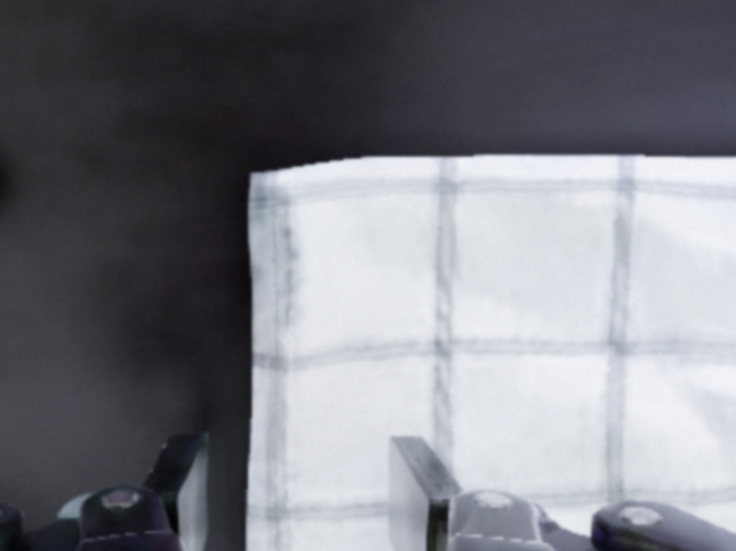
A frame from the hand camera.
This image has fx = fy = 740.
Along the optical axis, what's the offset from the surface at (116, 502) to the surface at (292, 508)?
Answer:
Roughly 6.7 centimeters.
Depth of the surface at (104, 40) from the viewer?
Answer:
About 15.4 centimeters.
Give me the depth of the surface at (135, 468).
Answer:
I'd estimate 16.8 centimeters.
